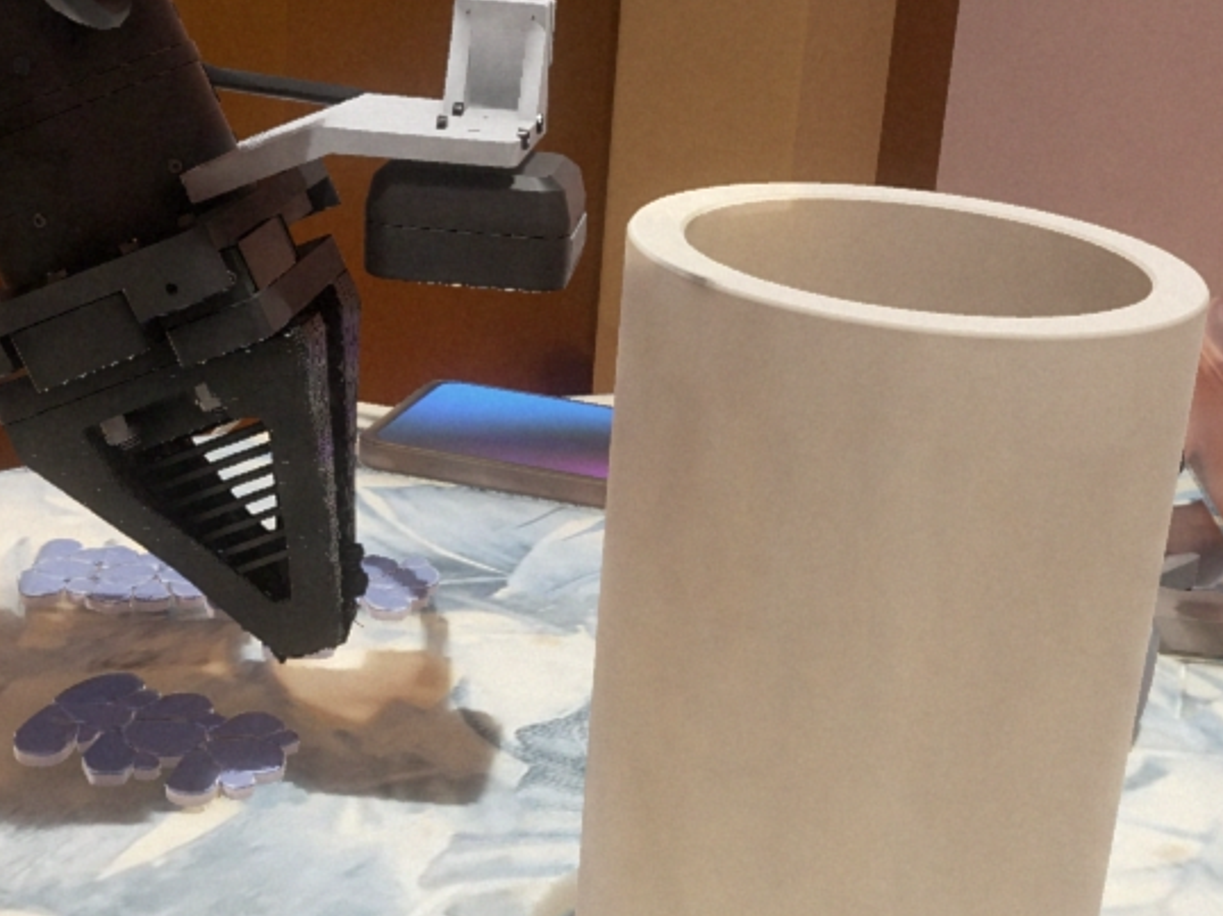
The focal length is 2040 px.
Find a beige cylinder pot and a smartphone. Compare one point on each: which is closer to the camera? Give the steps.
Beige cylinder pot: at (939, 742), depth ≈ 33.4 cm
Smartphone: at (442, 417), depth ≈ 69.5 cm
Depths: 33.4 < 69.5
Answer: beige cylinder pot
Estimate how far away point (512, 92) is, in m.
0.439
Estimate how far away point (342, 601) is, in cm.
46.0
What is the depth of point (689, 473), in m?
0.332
